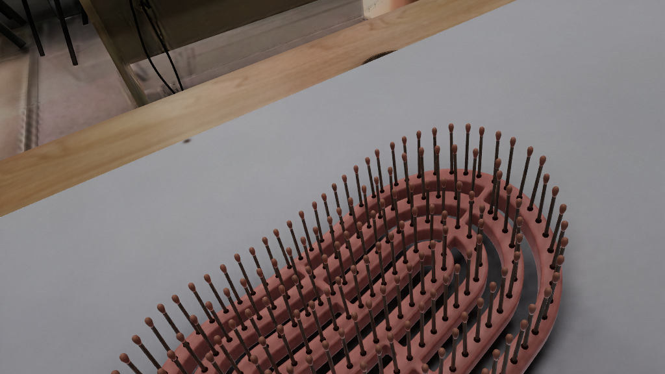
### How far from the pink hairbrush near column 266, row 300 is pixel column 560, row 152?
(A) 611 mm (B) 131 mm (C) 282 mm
(B) 131 mm

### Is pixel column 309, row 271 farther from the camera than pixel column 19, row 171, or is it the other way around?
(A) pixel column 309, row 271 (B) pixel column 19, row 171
(B) pixel column 19, row 171

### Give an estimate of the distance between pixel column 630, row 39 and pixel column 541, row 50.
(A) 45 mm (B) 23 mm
(A) 45 mm

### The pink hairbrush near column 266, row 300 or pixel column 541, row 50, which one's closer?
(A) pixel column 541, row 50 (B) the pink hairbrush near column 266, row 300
(B) the pink hairbrush near column 266, row 300

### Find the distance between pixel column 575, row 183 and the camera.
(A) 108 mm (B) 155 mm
(B) 155 mm

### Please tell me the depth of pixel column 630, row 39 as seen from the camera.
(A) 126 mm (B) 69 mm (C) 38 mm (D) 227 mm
(D) 227 mm

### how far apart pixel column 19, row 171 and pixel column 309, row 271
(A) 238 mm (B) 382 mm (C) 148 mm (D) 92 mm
(A) 238 mm

